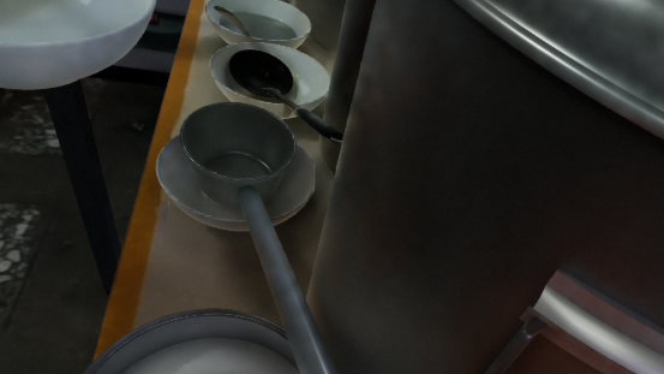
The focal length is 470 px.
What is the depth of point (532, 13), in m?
0.14
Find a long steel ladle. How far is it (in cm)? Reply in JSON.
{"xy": [256, 154], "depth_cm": 59.5}
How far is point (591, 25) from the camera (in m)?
0.13
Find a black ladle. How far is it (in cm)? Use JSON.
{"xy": [256, 66], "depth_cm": 73.4}
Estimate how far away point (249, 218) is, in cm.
45.2
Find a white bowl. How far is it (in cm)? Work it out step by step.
Position in the image: (282, 16)
Opposite edges: (207, 16), (310, 24)
Span in the image = √((310 - 207)² + (24 - 16)²) = 103 px
True span ≈ 17.0 cm
Depth = focal length · true span / span in the image = 470 · 17.0 / 103 = 77.6 cm
